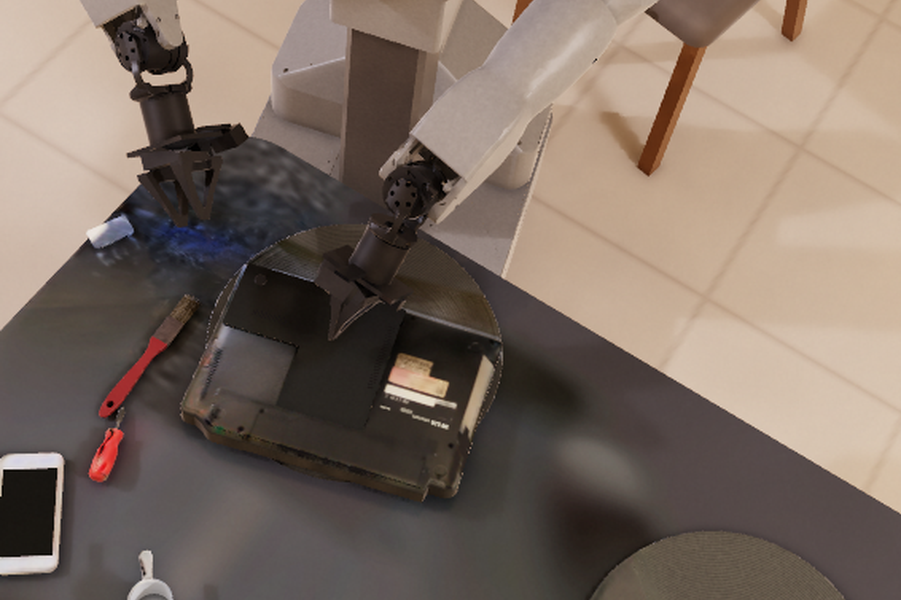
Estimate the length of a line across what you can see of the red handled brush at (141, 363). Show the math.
Actual span ≈ 19.1 cm
Opposite edges: (100, 416), (194, 298)
Apparent span = √((194 − 100)² + (416 − 298)²) = 151 px
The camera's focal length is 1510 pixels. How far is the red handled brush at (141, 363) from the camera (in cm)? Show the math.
Depth = focal length × actual span ÷ apparent span = 1510 × 19.1 ÷ 151 = 191.0 cm
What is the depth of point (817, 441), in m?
2.876
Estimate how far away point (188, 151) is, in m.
1.803
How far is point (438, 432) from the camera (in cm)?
185.5
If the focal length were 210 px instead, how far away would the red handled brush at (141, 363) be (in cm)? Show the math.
Depth = focal length × actual span ÷ apparent span = 210 × 19.1 ÷ 151 = 26.6 cm
